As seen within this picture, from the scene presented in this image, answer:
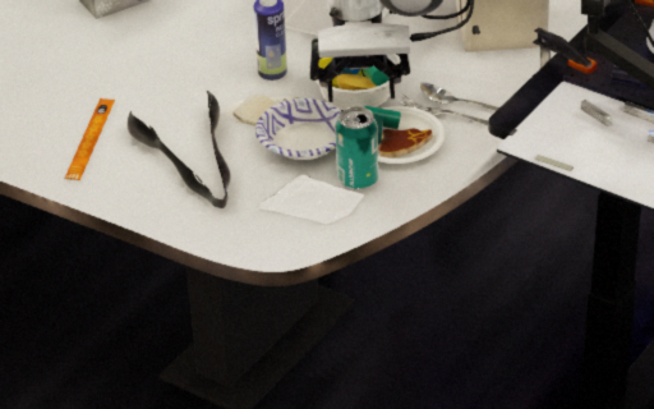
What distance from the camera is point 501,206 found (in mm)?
4515

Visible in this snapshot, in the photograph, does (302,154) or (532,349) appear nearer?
(302,154)

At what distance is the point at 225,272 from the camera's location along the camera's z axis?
3.25 meters

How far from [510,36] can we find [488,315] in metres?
0.80

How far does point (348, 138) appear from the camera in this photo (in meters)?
3.30

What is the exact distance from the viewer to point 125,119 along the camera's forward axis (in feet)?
11.59

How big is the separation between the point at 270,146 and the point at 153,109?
0.840 ft

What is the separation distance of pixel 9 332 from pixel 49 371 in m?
0.14

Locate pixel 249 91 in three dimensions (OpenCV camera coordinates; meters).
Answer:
(-0.128, -0.187, 3.581)

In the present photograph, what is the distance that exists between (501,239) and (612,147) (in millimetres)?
1259

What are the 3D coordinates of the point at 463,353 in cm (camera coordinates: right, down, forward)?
(26.2, 28.7, 416.7)

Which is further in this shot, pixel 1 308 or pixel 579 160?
pixel 1 308

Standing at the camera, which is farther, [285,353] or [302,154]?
[285,353]

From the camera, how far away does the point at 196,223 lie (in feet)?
10.88

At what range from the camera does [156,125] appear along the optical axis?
351.6 cm

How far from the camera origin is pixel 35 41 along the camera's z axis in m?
3.72

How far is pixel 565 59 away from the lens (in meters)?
3.37

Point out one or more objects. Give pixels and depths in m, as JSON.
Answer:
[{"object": "green soda can", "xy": [350, 138], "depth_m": 3.296}, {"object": "toy steak", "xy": [400, 143], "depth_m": 3.427}, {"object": "spray bottle", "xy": [276, 37], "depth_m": 3.548}, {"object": "white board", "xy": [631, 164], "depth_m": 3.150}, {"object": "patterned paper bowl", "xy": [298, 118], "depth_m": 3.496}]
